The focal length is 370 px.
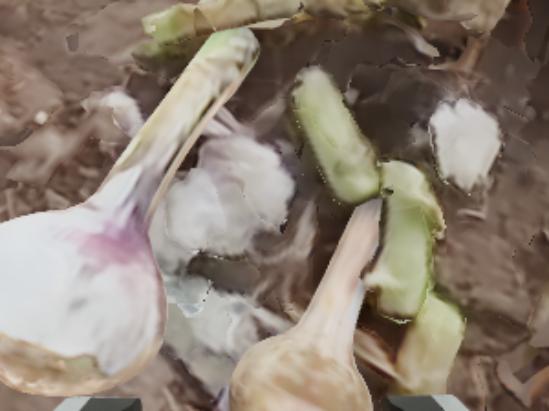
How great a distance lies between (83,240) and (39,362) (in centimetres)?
3.1

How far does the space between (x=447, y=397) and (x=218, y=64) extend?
113 mm

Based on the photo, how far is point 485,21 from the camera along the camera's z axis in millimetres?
117

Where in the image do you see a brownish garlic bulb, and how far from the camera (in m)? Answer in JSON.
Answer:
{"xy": [308, 382], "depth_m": 0.094}

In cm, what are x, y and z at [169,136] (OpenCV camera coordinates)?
(-3.2, -2.1, 11.4)

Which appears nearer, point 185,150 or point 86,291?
point 86,291

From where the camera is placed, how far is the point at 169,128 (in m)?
0.11

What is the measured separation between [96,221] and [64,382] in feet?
0.14

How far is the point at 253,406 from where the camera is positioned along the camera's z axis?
9.4cm

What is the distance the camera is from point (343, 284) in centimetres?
11.4

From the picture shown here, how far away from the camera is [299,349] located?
0.333 feet

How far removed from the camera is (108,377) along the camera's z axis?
9.6 cm

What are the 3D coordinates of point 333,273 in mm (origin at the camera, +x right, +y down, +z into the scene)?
(19, 21, 117)

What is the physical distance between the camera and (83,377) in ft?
0.31

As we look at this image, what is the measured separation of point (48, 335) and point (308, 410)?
66 millimetres

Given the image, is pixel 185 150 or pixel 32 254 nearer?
pixel 32 254

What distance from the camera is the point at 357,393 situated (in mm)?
98
